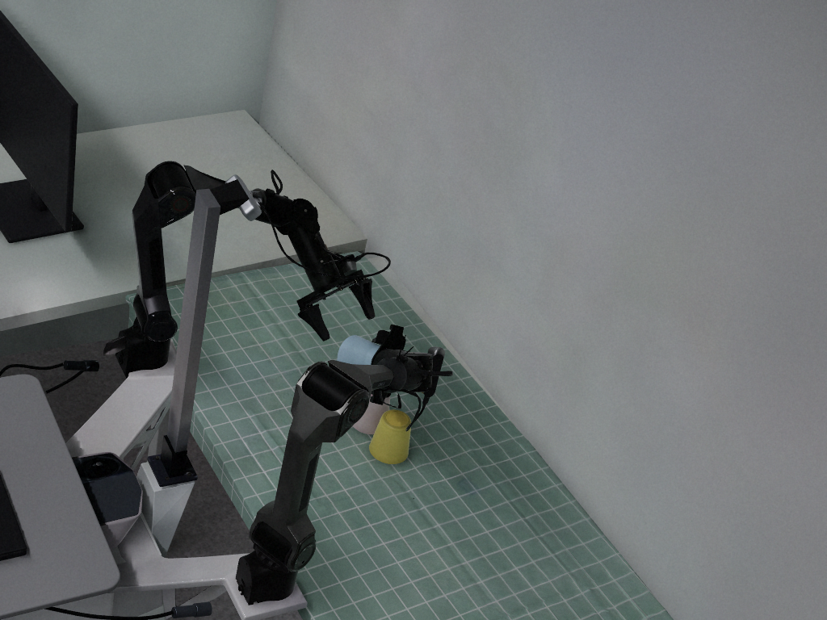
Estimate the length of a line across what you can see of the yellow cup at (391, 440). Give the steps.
Actual size ≈ 10.2 cm
Endpoints: (383, 462), (404, 412)
Apparent size = sqrt((404 - 383)^2 + (462 - 412)^2) = 54 px
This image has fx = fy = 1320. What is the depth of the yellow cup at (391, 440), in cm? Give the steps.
Distance from the camera = focal length * actual size / apparent size = 1320 * 10.2 / 54 = 249.3 cm
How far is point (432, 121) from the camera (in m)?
2.742
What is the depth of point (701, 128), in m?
2.057
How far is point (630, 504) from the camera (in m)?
2.364
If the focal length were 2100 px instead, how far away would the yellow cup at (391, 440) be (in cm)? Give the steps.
Distance from the camera = focal length * actual size / apparent size = 2100 * 10.2 / 54 = 396.7 cm
